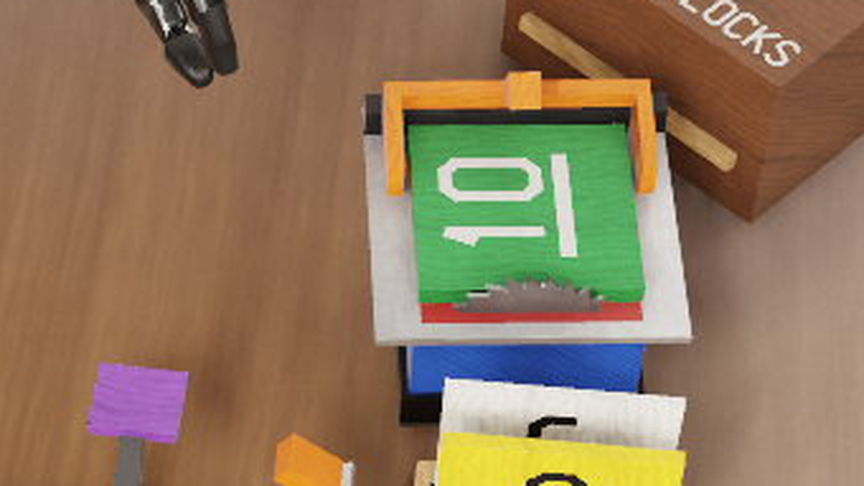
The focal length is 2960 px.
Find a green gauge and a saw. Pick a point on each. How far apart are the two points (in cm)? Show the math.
Green gauge: at (461, 171), depth ≈ 150.6 cm
Saw: at (567, 349), depth ≈ 147.9 cm
Difference in the image plane ≈ 10.6 cm
Depth difference = 150.6 − 147.9 = 2.7 cm
Straight-line distance = √(difference in the image plane² + depth difference²) = √(10.6² + 2.7²) = 10.9 cm
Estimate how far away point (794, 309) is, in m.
1.568
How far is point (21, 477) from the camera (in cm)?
150.3
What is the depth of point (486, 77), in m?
1.665
